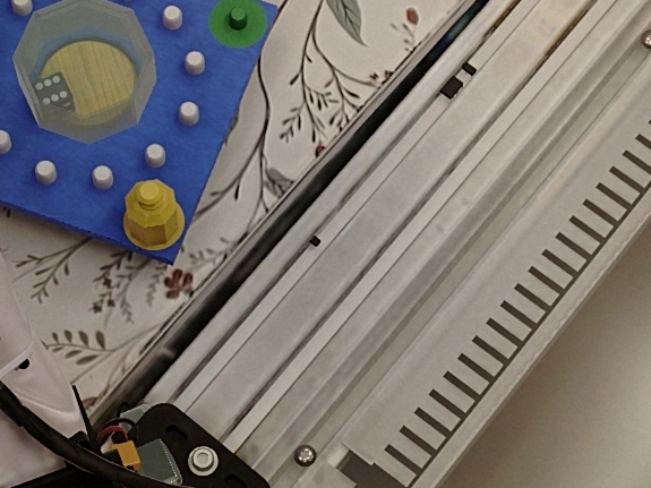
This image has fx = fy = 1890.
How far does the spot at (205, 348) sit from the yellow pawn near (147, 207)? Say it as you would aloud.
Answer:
Eight centimetres
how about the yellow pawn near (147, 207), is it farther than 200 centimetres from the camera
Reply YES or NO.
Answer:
NO
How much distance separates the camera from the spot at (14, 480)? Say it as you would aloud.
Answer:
Sixty-nine centimetres
